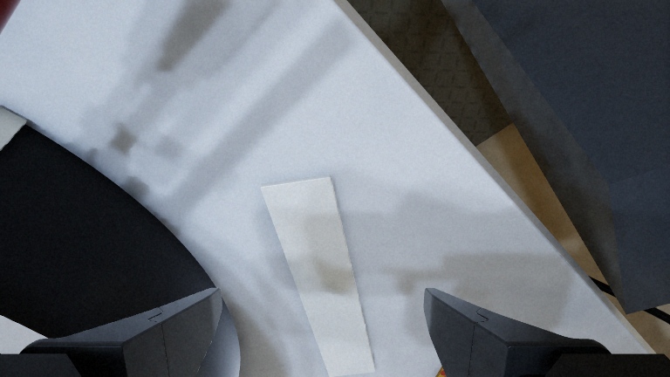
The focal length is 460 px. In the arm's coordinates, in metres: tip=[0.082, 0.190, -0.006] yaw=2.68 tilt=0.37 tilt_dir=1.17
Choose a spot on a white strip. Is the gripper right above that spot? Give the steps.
White strip: at (313, 222)
Going straight down, the gripper lands at: (322, 190)
Offset right in the picture ≈ -0.005 m
Offset up in the picture ≈ -0.024 m
Picture right, in the arm's axes = (cos(yaw), sin(yaw)) = (cos(2.68), sin(2.68)) = (-0.895, 0.445)
Picture up, in the arm's axes = (-sin(yaw), cos(yaw)) = (-0.445, -0.895)
Move = offset right × picture right + offset up × picture up = -0.005 × (-0.895, 0.445) + (-0.024) × (-0.445, -0.895) = (0.015, 0.019) m
Target = tip + move = (0.082, 0.190) + (0.015, 0.019) = (0.097, 0.209) m
Distance to move = √(0.015² + 0.019²) = 0.024 m
Lined up (within 0.02 m)? 0.024 ≥ 0.02, so no
